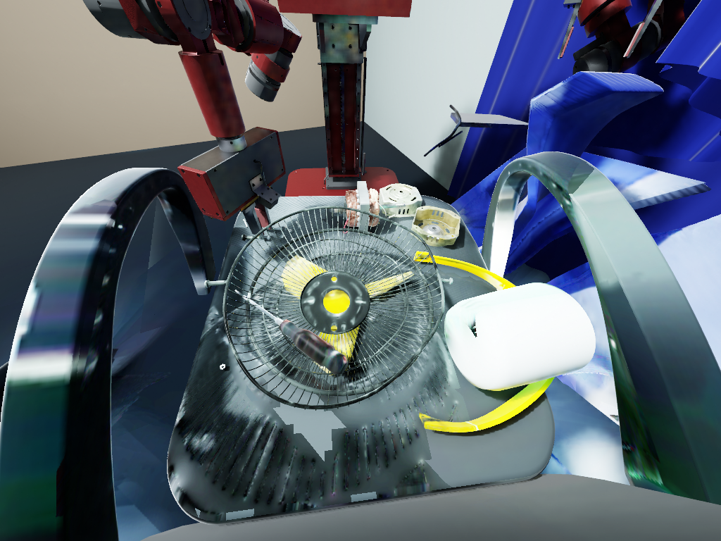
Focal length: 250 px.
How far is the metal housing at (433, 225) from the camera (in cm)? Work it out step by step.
Physical span ≈ 9.2 cm
Edge pixels: (412, 221), (459, 232)
Span in pixels = √((459 − 412)² + (232 − 221)²) = 48 px
Depth = focal length × physical span ÷ span in pixels = 250 × 9.2 ÷ 48 = 47.9 cm
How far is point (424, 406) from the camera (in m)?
0.30
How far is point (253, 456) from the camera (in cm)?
26.4
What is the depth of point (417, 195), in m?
0.55
